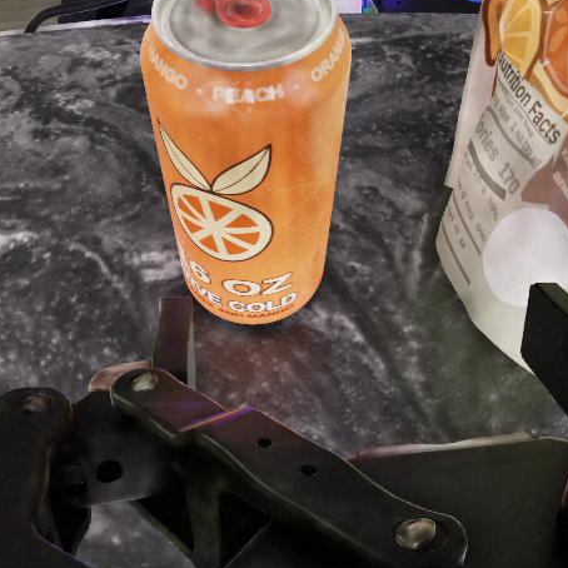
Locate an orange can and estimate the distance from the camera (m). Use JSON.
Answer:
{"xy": [249, 250], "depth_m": 0.236}

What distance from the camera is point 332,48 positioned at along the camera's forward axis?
17.9 centimetres

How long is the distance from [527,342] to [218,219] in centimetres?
11.0

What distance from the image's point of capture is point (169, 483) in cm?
11.7

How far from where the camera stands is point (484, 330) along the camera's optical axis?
30.0 centimetres

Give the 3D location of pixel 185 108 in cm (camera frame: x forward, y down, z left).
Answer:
(17.7, -4.9, 2.7)

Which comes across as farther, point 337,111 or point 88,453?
point 337,111

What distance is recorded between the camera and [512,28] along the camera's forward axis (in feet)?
0.75

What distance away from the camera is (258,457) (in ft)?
0.29

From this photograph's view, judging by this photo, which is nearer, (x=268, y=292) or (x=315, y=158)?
(x=315, y=158)

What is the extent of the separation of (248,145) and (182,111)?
0.02m

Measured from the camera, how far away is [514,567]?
0.08 meters

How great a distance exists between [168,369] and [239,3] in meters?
0.11

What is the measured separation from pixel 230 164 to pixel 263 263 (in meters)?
0.06

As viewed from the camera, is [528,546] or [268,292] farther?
[268,292]

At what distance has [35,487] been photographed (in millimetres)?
88

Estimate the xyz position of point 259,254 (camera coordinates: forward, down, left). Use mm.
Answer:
(239, -11, 9)

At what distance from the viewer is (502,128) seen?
246mm
